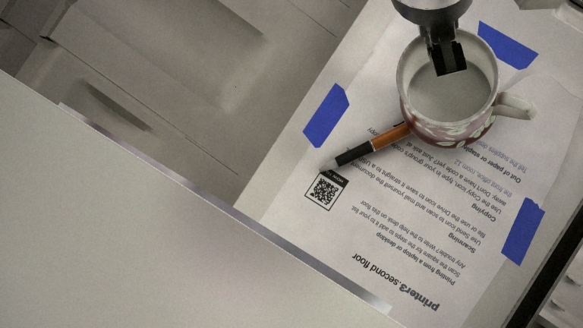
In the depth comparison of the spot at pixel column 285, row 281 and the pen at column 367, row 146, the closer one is the spot at pixel column 285, row 281.
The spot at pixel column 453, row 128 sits 1.77 meters from the camera.
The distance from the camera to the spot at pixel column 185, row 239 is 1.05 meters.
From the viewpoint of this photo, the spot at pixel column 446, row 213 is 1.85 meters away.
